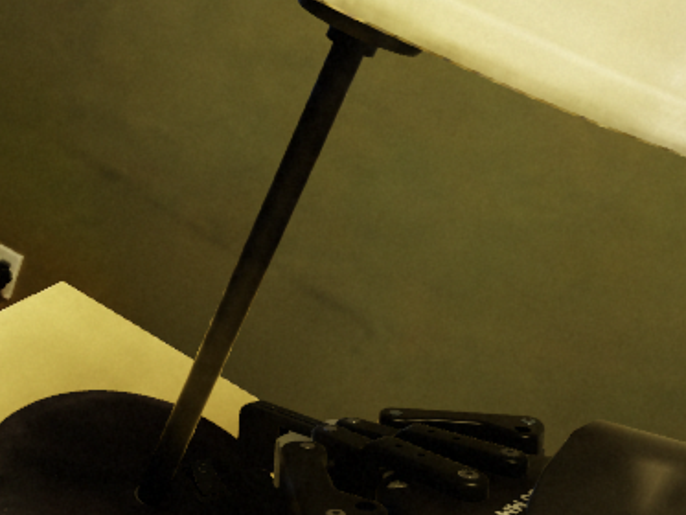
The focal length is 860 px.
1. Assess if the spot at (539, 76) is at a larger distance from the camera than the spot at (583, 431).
no
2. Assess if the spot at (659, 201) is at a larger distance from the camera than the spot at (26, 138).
no
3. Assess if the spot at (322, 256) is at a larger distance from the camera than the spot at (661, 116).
yes
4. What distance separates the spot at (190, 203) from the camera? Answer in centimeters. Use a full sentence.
Measured from the camera, the spot at (190, 203) is 181 cm away.
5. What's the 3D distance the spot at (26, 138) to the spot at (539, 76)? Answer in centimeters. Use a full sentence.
The real-world distance between the spot at (26, 138) and the spot at (539, 76) is approximately 190 cm.
